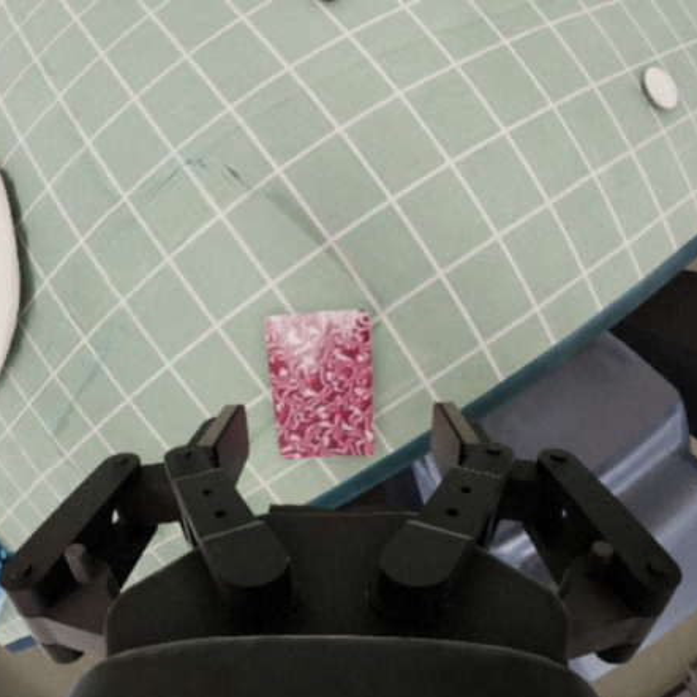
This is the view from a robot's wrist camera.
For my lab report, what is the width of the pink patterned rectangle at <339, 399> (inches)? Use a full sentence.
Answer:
The pink patterned rectangle at <339, 399> is roughly 2.2 inches across.
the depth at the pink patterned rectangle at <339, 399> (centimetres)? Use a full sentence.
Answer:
In camera coordinates, the pink patterned rectangle at <339, 399> has a depth of 22.8 centimetres.
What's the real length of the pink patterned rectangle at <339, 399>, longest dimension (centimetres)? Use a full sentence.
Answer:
Tip to tip, the pink patterned rectangle at <339, 399> measures about 8.5 centimetres.
